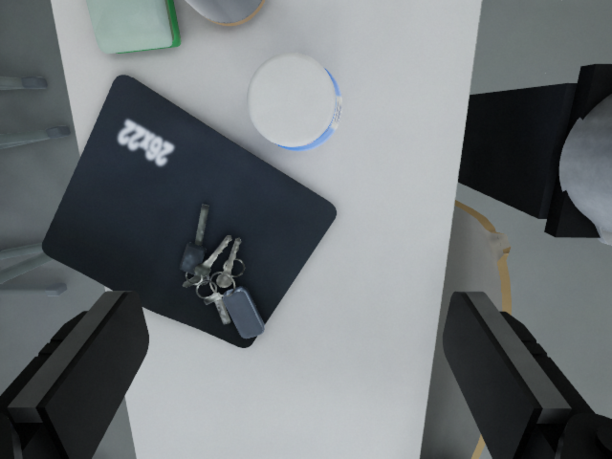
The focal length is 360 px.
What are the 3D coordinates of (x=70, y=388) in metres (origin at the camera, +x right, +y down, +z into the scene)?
(-0.046, 0.031, 0.069)

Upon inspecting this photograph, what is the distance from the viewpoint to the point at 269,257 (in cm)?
40.6

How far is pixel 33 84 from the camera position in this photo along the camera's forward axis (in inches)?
41.18

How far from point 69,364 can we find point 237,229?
0.33 meters

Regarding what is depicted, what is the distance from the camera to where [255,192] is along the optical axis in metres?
0.38

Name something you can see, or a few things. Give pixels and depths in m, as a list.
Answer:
- chair (58,131): 1.082 m

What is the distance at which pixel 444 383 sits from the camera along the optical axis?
0.51m

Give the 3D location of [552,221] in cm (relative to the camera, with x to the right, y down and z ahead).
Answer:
(26.8, -0.9, 38.7)

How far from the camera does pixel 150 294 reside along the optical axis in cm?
41.2

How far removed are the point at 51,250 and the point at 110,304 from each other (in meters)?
0.40

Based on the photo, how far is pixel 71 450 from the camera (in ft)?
0.23

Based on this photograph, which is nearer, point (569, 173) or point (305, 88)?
point (305, 88)

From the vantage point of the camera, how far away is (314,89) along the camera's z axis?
156 mm

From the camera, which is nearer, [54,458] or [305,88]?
[54,458]

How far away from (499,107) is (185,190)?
16.49 inches

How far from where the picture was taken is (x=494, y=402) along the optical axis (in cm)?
7.5

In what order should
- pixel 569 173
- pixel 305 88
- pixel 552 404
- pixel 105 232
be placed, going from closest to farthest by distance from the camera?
pixel 552 404 → pixel 305 88 → pixel 569 173 → pixel 105 232
